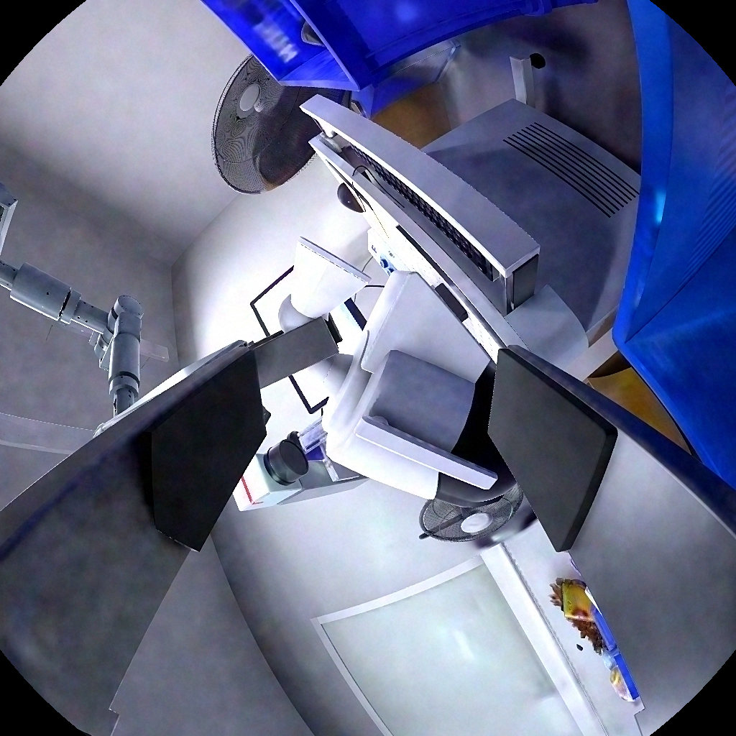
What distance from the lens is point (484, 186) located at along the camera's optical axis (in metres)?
0.68

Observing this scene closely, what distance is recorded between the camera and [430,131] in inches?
54.36

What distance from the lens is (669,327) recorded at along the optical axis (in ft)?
0.89

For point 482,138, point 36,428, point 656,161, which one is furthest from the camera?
point 36,428

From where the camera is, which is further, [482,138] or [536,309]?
[482,138]

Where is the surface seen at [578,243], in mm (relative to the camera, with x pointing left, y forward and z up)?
(-461, 558, 274)

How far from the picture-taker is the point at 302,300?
21.1 centimetres

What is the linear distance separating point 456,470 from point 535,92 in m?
1.25

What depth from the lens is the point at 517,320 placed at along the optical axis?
0.39 m

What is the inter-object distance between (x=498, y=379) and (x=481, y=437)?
143 mm

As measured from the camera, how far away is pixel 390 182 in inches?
21.74

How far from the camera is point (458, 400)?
208 millimetres

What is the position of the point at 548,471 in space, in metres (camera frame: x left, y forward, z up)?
(-0.037, 0.056, -0.021)

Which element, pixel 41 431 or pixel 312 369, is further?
pixel 41 431

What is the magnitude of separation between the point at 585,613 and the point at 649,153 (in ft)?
5.28

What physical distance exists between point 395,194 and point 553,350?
54.7 cm

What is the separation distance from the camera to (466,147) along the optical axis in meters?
0.73
